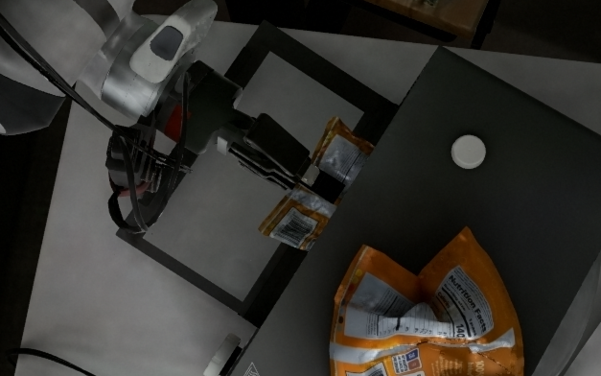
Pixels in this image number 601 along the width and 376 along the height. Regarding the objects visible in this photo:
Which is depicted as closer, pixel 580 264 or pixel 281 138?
pixel 580 264

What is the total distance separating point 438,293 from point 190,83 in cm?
28.5

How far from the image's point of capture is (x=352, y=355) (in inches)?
23.09

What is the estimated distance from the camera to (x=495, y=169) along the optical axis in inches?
25.70

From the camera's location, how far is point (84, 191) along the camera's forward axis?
87.9 centimetres

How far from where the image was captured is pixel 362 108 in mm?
853

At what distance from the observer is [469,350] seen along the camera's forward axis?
0.582 metres

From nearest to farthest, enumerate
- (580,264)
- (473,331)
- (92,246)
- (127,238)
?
(473,331) < (580,264) < (127,238) < (92,246)

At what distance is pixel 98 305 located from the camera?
846 mm

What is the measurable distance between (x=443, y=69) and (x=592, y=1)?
3.938 ft

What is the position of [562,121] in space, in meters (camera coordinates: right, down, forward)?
(0.219, -0.056, 0.661)

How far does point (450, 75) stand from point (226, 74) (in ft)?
0.872

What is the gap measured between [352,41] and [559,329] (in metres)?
0.408

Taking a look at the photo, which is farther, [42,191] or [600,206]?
[42,191]

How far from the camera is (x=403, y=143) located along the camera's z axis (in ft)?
2.172

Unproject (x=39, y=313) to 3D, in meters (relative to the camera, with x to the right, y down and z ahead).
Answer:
(-0.276, 0.132, 0.847)

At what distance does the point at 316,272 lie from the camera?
0.638 m
